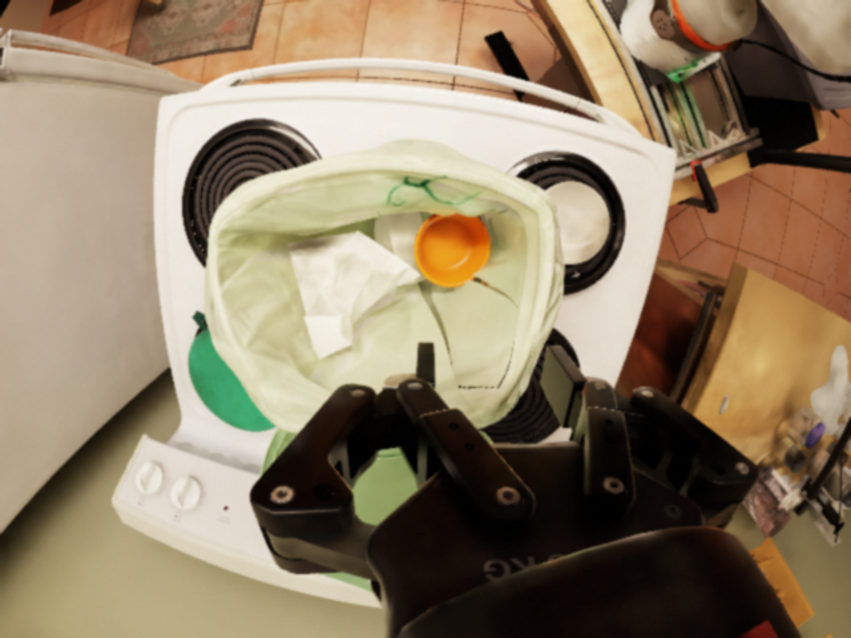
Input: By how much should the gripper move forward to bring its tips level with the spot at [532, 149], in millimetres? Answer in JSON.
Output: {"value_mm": 302}
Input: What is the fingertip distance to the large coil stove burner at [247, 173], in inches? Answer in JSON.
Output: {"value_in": 16.6}
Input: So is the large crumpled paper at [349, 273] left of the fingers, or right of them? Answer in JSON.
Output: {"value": "left"}
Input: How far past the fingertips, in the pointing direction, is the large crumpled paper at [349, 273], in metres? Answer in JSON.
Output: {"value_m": 0.172}
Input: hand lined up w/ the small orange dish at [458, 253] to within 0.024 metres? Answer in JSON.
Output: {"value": true}
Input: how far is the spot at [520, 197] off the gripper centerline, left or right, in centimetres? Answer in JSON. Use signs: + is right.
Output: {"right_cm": 3.4}
